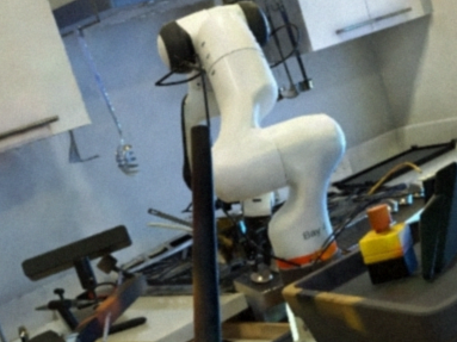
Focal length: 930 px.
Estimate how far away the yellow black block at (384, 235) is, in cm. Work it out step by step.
True size ≈ 11.7 cm
Opposite edges: (378, 206), (394, 279)
Apparent size = √((394 - 378)² + (279 - 206)²) = 75 px
Distance from the camera = focal length · true size / apparent size = 930 · 11.7 / 75 = 145.1 cm
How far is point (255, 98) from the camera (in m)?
1.637
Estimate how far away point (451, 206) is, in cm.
149.0
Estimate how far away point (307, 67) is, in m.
3.419
